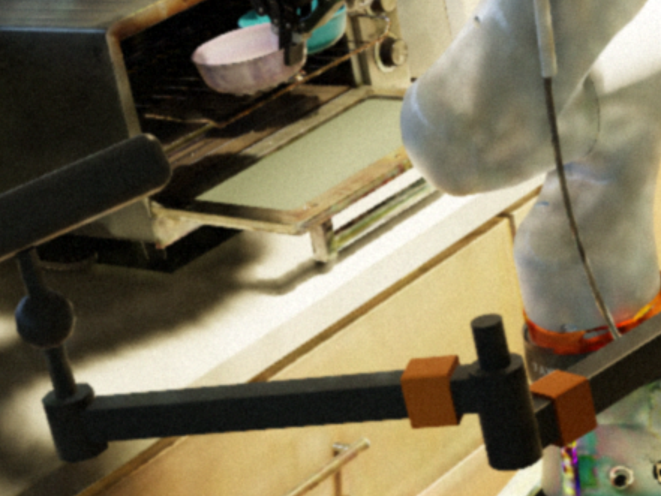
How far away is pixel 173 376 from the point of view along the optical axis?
1896 millimetres

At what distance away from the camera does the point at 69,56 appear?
2.10 m

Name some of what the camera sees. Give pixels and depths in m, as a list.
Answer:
- bowl (222, 60): 2.126 m

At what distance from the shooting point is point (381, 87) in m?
2.33

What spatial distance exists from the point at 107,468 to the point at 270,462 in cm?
20.8

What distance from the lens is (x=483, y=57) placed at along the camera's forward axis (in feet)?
5.16

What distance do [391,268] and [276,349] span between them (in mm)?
174

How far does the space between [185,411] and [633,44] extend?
645 millimetres

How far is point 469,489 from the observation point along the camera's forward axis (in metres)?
2.21

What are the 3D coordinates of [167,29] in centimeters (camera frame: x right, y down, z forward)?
(-18.8, -25.2, 249.2)

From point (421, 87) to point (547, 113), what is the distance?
0.349ft

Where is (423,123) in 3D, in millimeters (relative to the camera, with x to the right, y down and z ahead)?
(68, -91, 1589)

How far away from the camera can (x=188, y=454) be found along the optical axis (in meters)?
1.89

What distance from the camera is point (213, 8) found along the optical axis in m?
2.43

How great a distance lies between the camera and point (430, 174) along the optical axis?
5.272 feet
